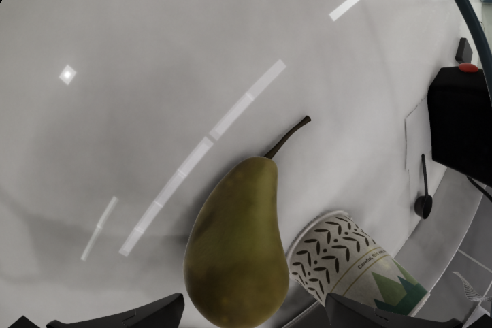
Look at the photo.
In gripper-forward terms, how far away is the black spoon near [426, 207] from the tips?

0.16 m

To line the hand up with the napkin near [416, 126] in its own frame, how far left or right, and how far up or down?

0.21 m to the right and 0.12 m up

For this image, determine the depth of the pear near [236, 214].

0.11 m

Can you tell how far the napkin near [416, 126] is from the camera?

0.21 m

